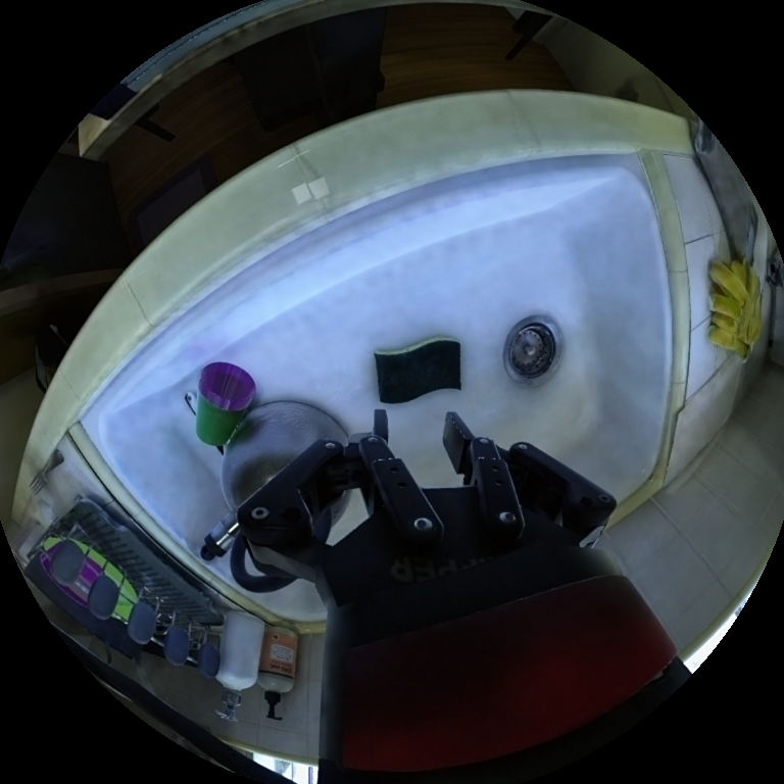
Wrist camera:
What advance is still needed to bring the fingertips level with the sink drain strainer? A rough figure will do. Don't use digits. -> Twenty-three centimetres.
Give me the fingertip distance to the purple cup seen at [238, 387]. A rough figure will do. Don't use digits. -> Thirty centimetres.
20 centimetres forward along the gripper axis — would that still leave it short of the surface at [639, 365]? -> No.
